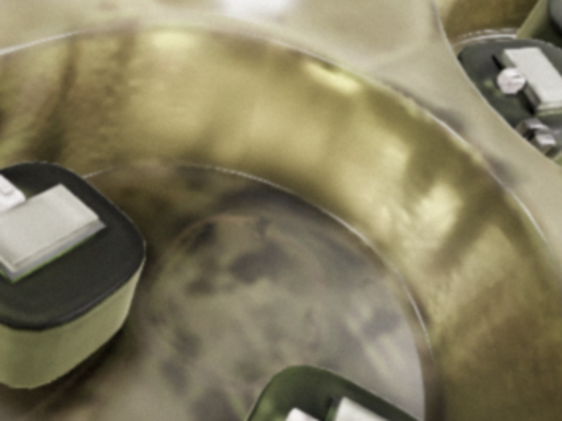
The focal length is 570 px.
What's the depth of the point at (x=298, y=258) in this frame? Report lengths in millimetres.
119mm
Report the depth value at the point at (x=456, y=22). Report lengths in millimetres.
170mm
What distance is the point at (x=504, y=279) from the camera at? Report lengths in millimetres.
100mm
